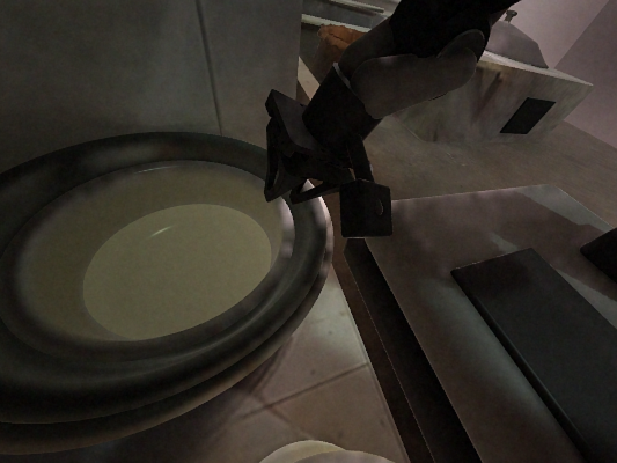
Looking through the camera, the bowl near (76,264) is about 27.2 centimeters away.
The estimated depth of the spot at (73,182) from the camera is 28.8 centimeters.
Along the camera's viewing axis, the spot at (353,203) is 15.0 centimeters out.
The estimated depth of the spot at (502,23) from the camera is 91.7 centimeters.
The vector from the spot at (115,148) to the bowl near (76,264) has a length of 14.5 centimeters.
